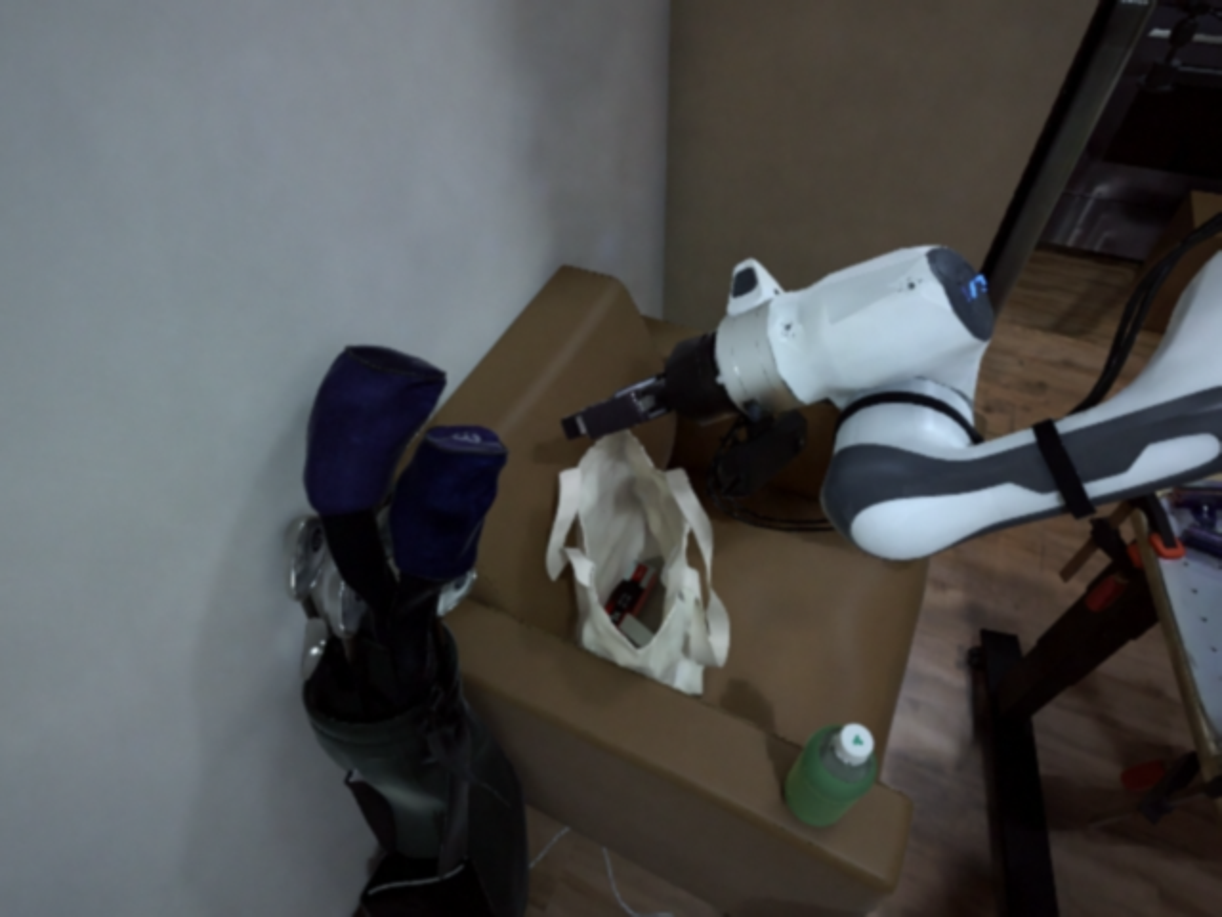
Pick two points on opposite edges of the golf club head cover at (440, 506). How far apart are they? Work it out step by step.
Physical size ≈ 26.6 cm
Endpoints: (395, 655), (465, 426)
Apparent size = √((465 − 395)² + (655 − 426)²) = 239 px
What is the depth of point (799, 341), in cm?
50.0
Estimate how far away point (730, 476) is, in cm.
54.2
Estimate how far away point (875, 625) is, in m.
1.17
